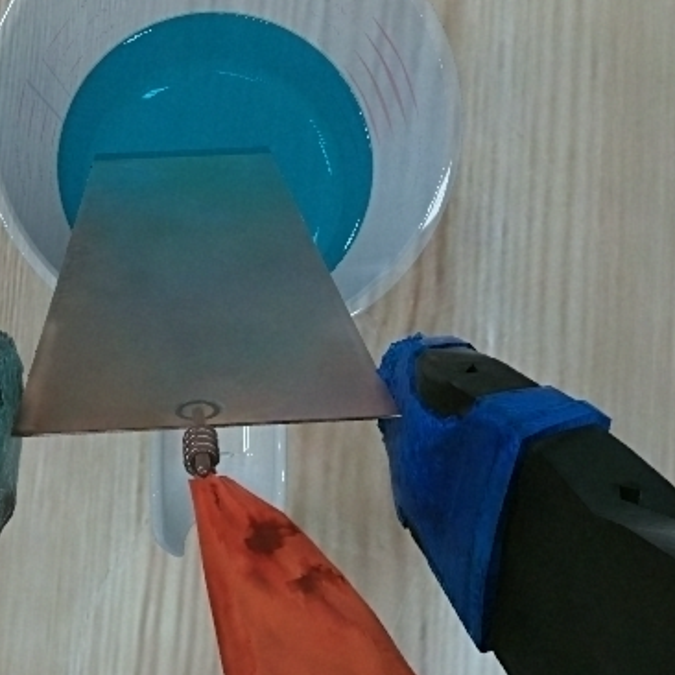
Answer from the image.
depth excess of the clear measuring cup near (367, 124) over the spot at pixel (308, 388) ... 12.5 centimetres
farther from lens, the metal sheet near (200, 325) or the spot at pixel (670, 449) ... the spot at pixel (670, 449)
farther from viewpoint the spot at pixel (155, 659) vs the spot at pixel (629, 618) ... the spot at pixel (155, 659)
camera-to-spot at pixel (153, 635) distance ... 27.7 centimetres
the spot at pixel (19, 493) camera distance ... 27.3 centimetres
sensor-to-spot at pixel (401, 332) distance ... 28.8 centimetres
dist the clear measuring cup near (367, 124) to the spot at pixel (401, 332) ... 6.3 centimetres
